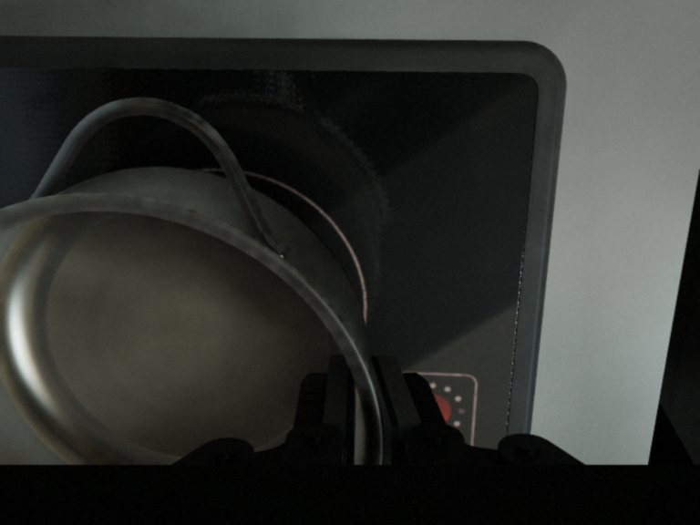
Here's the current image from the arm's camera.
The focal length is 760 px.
the point at (253, 373) depth from viewpoint:
23 centimeters
range to the point at (116, 167):
24 centimeters
the point at (565, 410) → the point at (378, 463) length:
10 centimeters
camera-to-point at (565, 410) distance:
26 centimeters
camera-nearest of the point at (101, 336) and the point at (378, 463):
the point at (378, 463)
distance camera to the point at (516, 266):
24 centimeters
